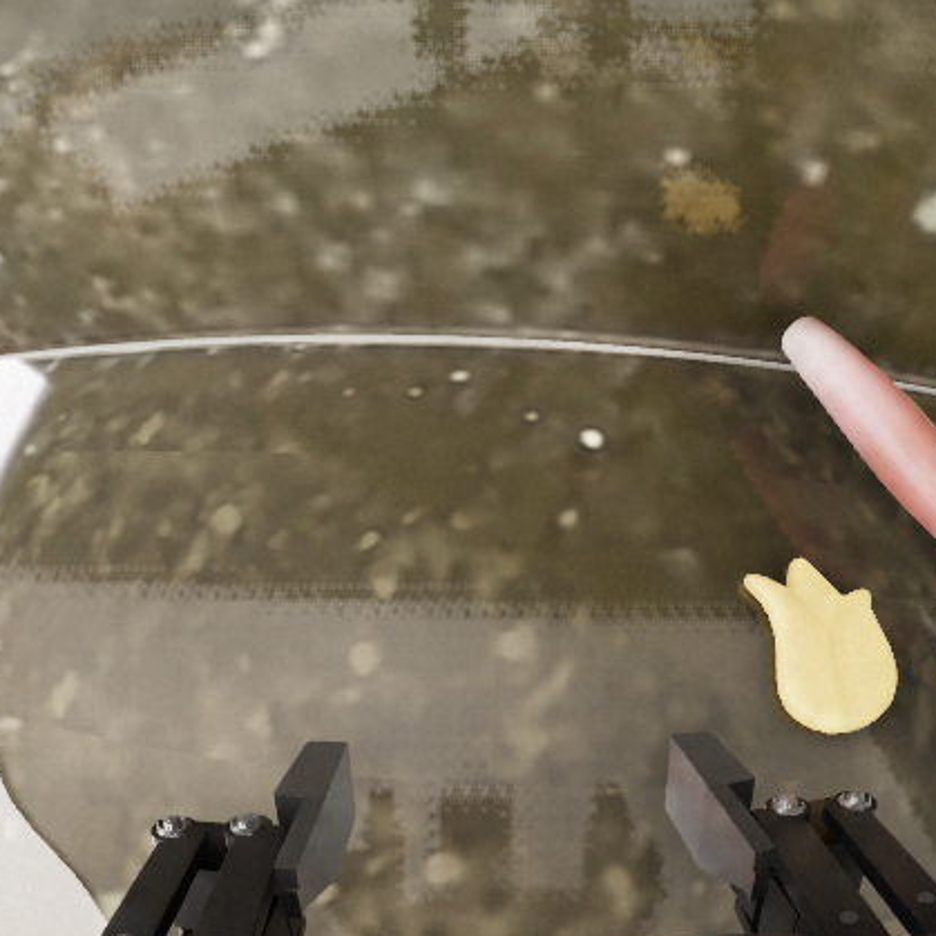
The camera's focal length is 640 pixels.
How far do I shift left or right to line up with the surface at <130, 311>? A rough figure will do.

Left 12 centimeters

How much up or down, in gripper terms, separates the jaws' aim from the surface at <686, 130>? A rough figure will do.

Up 14 centimeters

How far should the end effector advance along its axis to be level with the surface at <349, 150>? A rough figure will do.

About 5 centimeters

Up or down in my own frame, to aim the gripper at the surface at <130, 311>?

Up

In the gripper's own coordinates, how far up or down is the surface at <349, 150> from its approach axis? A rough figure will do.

Up 13 centimeters

